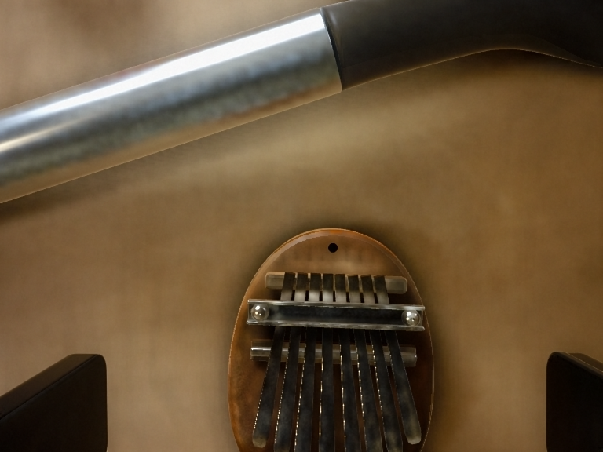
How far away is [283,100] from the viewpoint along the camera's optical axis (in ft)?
0.369

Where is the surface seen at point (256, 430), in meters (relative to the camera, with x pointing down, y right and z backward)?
(0.047, -0.010, -0.116)

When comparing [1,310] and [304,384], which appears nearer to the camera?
[304,384]

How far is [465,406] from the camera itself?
139mm

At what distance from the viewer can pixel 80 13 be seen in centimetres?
14.0

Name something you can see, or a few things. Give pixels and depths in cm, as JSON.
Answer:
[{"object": "small brown wooden thumb piano", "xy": [340, 350], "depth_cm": 11.9}]

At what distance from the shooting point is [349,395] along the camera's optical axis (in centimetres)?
11.7

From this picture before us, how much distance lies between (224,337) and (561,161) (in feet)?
0.345

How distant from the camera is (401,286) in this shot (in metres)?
0.119

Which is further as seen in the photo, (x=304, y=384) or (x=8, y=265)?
(x=8, y=265)

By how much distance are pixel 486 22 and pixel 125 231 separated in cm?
10.6

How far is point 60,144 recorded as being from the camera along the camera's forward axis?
0.368ft

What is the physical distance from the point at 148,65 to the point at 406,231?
7.8 centimetres

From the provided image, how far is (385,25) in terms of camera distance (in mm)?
107

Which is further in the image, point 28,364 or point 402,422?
point 28,364

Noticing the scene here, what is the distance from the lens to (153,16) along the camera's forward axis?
140 mm

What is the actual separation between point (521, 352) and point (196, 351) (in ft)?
0.296

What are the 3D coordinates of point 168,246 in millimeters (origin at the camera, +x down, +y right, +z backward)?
(6, -37, -140)
